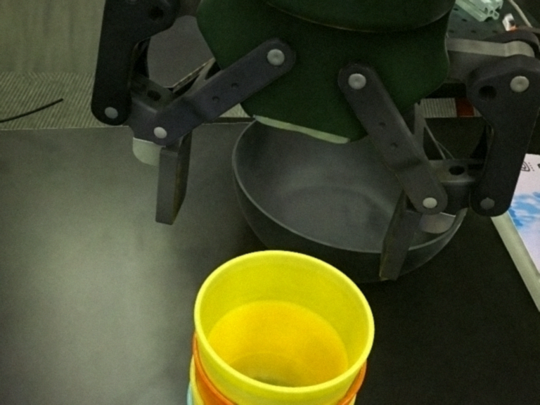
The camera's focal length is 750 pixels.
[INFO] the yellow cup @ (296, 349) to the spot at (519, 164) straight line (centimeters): 17.0
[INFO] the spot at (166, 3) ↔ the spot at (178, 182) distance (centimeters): 7.7
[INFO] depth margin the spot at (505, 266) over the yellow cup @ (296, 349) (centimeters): 19.7
